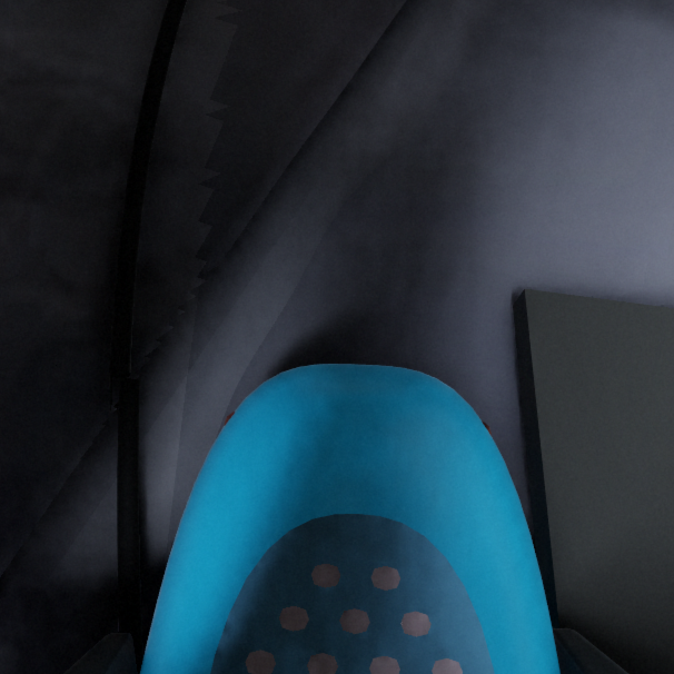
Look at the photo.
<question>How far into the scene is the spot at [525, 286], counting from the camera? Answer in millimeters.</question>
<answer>143 mm</answer>
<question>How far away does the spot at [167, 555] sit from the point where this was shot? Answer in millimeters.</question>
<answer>143 mm</answer>
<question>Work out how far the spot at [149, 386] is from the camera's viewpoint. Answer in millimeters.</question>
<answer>153 mm</answer>
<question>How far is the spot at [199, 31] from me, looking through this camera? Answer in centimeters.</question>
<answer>17.3 cm</answer>
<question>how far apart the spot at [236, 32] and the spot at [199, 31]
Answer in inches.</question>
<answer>0.3 in</answer>
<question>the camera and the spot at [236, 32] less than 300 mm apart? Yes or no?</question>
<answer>yes</answer>
